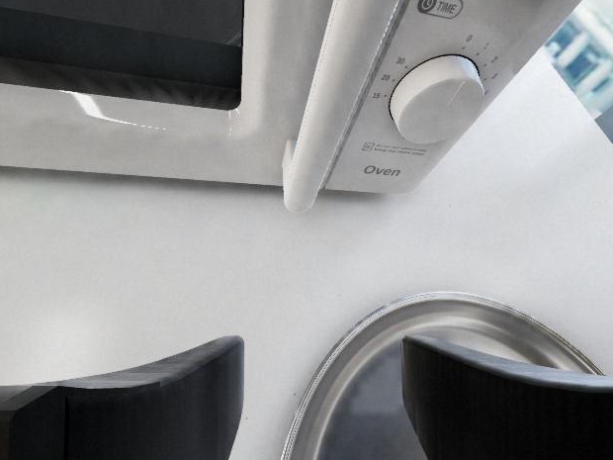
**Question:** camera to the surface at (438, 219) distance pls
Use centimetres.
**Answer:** 27.3 centimetres

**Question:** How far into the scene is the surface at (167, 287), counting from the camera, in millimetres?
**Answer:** 194 millimetres

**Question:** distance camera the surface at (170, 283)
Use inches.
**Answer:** 7.7 inches

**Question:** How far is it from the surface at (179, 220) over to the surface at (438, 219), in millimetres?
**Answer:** 219 millimetres

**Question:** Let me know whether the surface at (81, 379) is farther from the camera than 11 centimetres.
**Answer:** No

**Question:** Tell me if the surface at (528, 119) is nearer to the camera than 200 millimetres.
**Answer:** No

